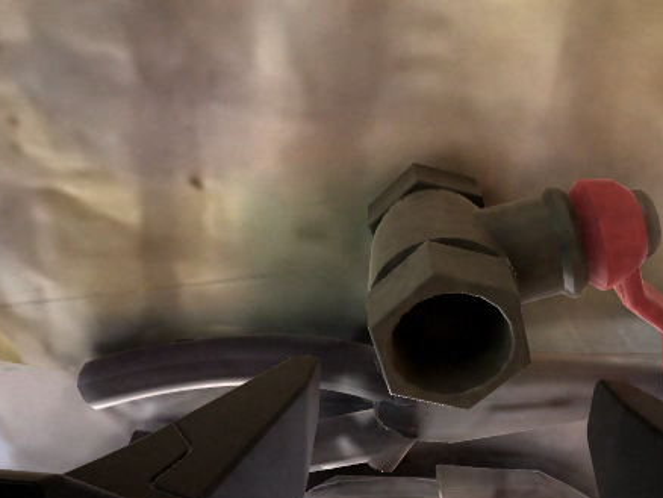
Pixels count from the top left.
From the wrist cam's point of view, where is the grey valve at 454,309 relative to the gripper's aim, horizontally and vertically, in cm?
Right: 0.1 cm; up: 0.7 cm
Q: in the gripper frame, how should the end effector translate to align with the surface at 205,167, in cm?
Left: 5.4 cm; up: 2.7 cm
Gripper pointing at the surface at 327,20 with under 3 cm of offset from its axis? Write 1 for yes and 0 for no.
0
Relative to where the hand is now, is the surface at 221,377 left or right?
Left
